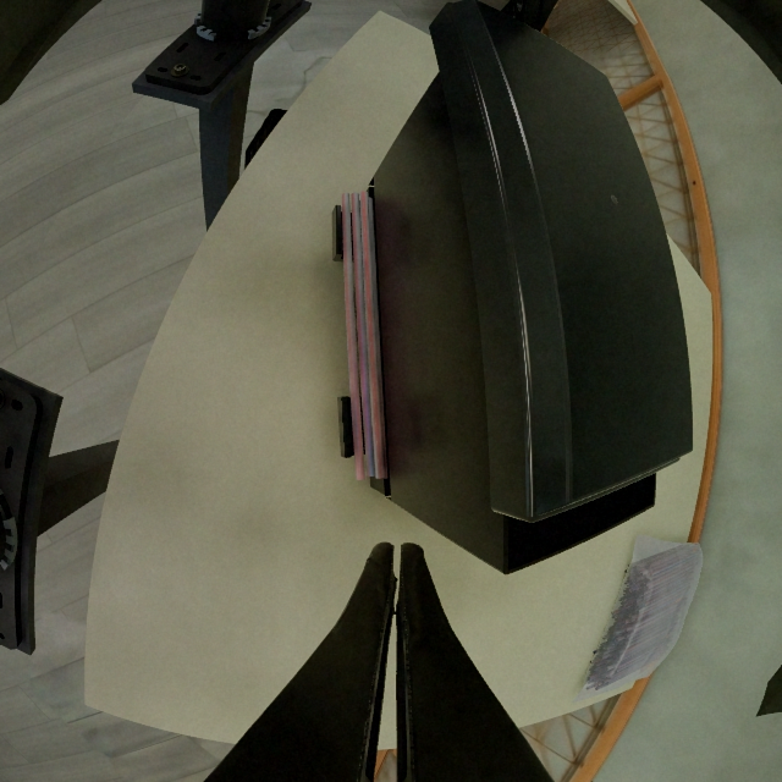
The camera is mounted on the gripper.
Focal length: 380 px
The forward offset of pixel (401,345) from the gripper's fingertips along the gripper's pointing direction is 13.4 centimeters.
Measured in the wrist cam image, the pink straw at (364,208)'s vertical distance from the end effector's aim line is 8.0 centimeters up.
The remaining forward travel before the fingers are even with the black box lid at (574,148) is 8.8 centimeters.
For pixel (504,656) versus pixel (566,449), the item nearer the tool tip is pixel (566,449).
In the end effector's frame, the black box lid at (574,148)'s up/down displacement from the approach line is 11.2 centimeters up.
On the wrist cam picture, pixel (401,345) is away from where the fingers aim, vertically, by 0.6 centimeters up.
The lateral offset of the pink straw at (364,208) from the gripper fingertips is 2.8 centimeters to the left.
